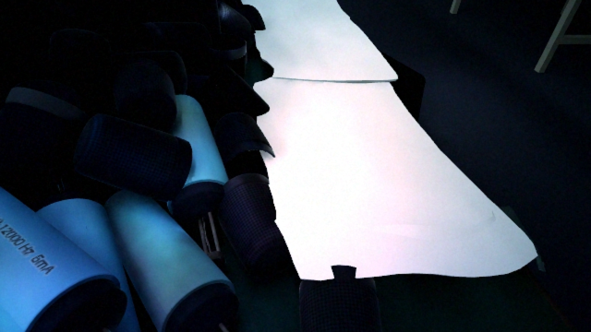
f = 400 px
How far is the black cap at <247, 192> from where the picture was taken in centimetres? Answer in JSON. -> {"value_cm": 20.8}
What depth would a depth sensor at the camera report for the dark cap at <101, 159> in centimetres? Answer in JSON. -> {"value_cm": 18.2}
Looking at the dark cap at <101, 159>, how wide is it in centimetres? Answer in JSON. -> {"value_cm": 3.3}
